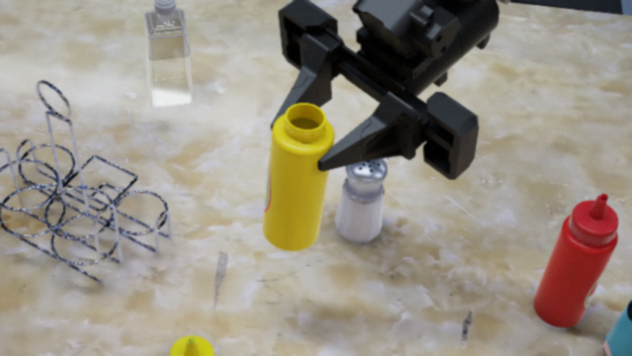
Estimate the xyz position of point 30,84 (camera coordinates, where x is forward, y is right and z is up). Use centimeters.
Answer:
(108.0, -30.5, 9.9)

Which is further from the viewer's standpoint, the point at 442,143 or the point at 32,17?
the point at 32,17

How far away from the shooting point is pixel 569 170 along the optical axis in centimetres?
104.7

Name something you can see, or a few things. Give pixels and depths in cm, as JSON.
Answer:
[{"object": "clear seasoning bottle", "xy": [177, 89], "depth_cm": 105.6}, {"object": "yellow mustard squeeze bottle", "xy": [300, 192], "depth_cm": 76.4}, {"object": "red ketchup squeeze bottle", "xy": [585, 267], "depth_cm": 84.8}, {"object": "silver wire rack", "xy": [54, 227], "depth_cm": 91.6}, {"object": "white seasoning bottle", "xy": [359, 225], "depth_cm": 94.6}]

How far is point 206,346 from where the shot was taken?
86.4cm

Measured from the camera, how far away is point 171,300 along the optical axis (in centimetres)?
91.1

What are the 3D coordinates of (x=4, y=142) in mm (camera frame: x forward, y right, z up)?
(1023, -315, 35)

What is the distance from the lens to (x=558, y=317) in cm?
90.6

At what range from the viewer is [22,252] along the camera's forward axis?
93.5 centimetres

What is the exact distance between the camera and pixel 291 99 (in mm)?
770

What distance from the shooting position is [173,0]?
991 millimetres

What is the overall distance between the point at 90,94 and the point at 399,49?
0.439 m

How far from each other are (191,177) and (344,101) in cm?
19.5

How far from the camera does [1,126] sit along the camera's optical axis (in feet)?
3.405

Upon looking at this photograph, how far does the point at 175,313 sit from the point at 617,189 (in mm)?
466

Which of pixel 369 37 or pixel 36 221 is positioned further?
pixel 36 221

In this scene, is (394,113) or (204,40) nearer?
(394,113)

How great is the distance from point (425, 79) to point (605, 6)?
1.782 ft
